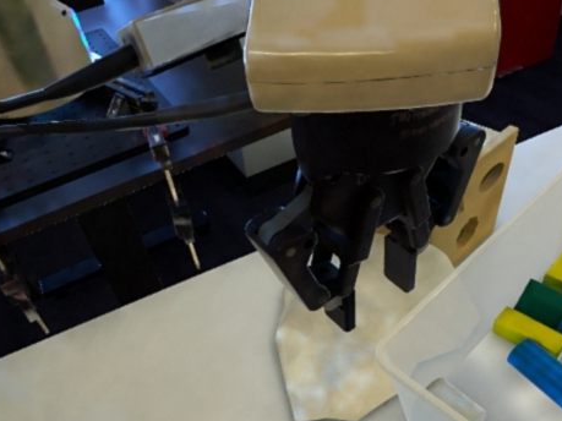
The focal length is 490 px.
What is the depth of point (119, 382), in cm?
52.7
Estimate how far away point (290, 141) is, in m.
1.891
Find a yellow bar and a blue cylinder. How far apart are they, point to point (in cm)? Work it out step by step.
Yellow bar: at (549, 339), depth ~ 46.1 cm
Blue cylinder: at (538, 371), depth ~ 43.5 cm
Difference in the image plane ~ 3.4 cm
Depth difference = 46.1 - 43.5 = 2.6 cm
Straight-line distance = sqrt(difference in the image plane**2 + depth difference**2) = sqrt(3.4**2 + 2.6**2) = 4.3 cm
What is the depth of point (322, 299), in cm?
25.6
